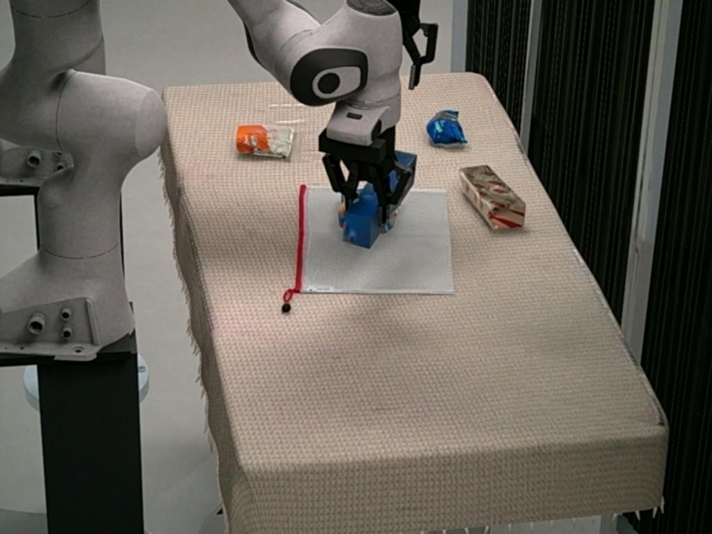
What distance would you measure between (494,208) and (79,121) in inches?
29.90

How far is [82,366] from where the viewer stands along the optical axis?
2.727 meters

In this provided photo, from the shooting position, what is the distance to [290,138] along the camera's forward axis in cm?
329.0

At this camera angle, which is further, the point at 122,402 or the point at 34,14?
the point at 122,402

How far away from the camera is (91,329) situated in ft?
8.846

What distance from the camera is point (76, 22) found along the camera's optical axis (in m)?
2.456

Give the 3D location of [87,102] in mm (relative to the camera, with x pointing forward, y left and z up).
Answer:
(2547, 350, 214)

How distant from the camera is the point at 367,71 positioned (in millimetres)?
2636

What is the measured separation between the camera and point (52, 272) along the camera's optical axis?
267.4cm

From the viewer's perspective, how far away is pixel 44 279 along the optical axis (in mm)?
2680

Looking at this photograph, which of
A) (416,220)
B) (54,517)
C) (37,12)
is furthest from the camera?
(416,220)

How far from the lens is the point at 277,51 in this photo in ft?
8.644

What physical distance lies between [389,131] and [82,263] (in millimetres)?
462

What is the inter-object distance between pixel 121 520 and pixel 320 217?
57.2 cm

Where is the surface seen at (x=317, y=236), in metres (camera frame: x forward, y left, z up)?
(3.015, 0.060, 0.047)

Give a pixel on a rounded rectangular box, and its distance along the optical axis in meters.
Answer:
(503,199), 3.049 meters

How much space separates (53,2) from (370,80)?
1.520 ft

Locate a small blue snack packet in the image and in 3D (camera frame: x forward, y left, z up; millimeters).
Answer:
[448, 126], at (3291, -155, 237)

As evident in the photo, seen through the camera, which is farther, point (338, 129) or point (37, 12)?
point (338, 129)
